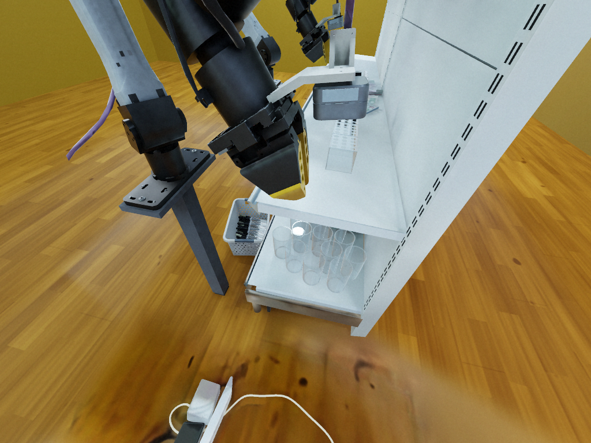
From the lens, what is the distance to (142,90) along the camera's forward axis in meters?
0.33

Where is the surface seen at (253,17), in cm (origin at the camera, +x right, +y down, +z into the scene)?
(-14.1, -68.6, 75.6)

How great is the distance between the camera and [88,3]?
0.27 m

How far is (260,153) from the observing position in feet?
0.67

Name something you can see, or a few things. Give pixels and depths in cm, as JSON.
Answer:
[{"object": "clear glass", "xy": [317, 263], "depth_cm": 69.2}, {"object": "clear pen holder", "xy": [340, 155], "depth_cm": 49.8}, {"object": "power strip", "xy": [208, 395], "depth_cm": 58.3}]

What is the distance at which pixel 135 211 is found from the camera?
40.1 cm

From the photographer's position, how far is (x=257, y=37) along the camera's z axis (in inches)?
29.84

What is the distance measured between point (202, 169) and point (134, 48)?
222 millimetres

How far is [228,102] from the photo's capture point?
183 mm

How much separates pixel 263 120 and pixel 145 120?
0.28 meters

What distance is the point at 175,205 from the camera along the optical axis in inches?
19.67

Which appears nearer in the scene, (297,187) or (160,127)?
(297,187)

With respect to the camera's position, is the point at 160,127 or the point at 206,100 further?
the point at 160,127

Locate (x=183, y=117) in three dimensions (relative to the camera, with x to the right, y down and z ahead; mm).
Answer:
(-193, -179, 390)

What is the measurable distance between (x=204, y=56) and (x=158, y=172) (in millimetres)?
314

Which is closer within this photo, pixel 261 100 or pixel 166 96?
pixel 261 100

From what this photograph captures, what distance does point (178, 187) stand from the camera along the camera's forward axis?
1.431 feet

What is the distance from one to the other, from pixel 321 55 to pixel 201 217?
60.3 centimetres
